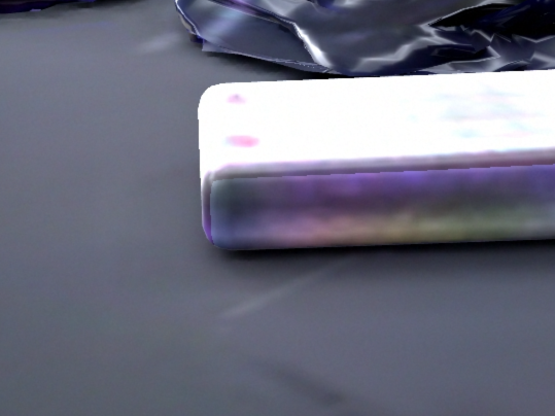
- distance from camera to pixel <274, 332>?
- Approx. 225 mm.
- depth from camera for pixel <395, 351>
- Approx. 218 mm.
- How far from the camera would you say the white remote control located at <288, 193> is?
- Approx. 245 mm.
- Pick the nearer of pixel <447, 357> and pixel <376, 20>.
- Pixel <447, 357>.
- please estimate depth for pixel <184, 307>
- Approx. 233 mm.
